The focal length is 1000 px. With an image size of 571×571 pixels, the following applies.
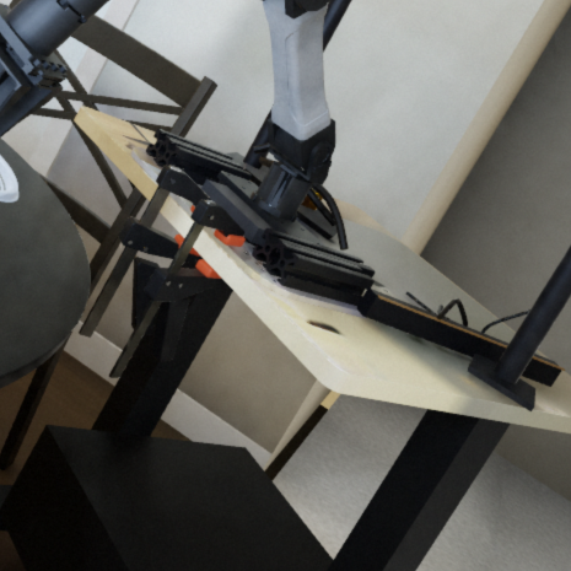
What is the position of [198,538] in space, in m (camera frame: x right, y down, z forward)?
(-0.138, 0.394, 1.634)

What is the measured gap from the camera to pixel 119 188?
1.862m

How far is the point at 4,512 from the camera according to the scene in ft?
5.635

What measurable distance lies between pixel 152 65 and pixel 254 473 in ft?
2.596

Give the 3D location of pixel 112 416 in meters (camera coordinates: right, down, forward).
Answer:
(-0.308, 0.231, 1.810)

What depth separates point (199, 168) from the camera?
1.424 m

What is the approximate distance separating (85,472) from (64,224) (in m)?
0.589

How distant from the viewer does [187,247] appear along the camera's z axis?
1.176 meters

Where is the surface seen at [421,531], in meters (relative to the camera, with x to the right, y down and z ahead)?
(0.175, 0.314, 1.352)

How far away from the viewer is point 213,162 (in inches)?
55.73

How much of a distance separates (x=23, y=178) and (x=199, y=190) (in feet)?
0.721

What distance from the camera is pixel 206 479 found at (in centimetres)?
181.3

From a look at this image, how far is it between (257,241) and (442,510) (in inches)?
16.74

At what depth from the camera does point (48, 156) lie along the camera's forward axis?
2587 mm

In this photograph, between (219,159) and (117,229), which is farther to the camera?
(117,229)

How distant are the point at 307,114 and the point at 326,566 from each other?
2.825 ft

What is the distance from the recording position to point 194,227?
3.817ft

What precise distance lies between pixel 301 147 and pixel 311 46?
0.145 m

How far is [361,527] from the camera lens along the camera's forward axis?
54.52 inches
